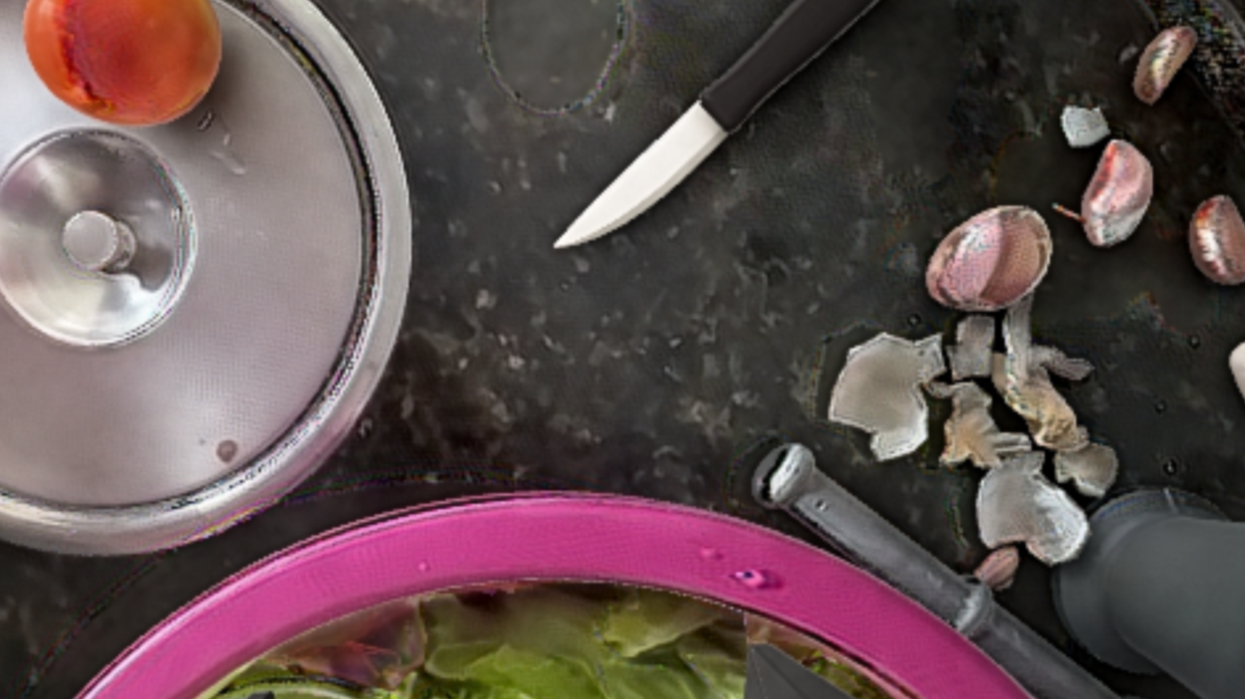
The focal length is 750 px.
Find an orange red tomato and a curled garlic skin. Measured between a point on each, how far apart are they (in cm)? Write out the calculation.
Orange red tomato: at (141, 59), depth ≈ 21.5 cm
Curled garlic skin: at (1045, 520), depth ≈ 25.4 cm
Gap across the image ≈ 31.7 cm
Depth gap = 25.4 - 21.5 = 3.9 cm
Distance = √(gap across the image² + depth gap²) = √(31.7² + 3.9²) = 31.9 cm
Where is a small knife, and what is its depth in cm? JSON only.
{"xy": [610, 212], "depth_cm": 25.4}
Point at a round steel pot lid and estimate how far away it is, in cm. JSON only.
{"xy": [85, 331], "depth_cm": 27.1}
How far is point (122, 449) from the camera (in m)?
0.264
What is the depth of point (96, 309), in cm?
27.6
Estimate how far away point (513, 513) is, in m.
0.174
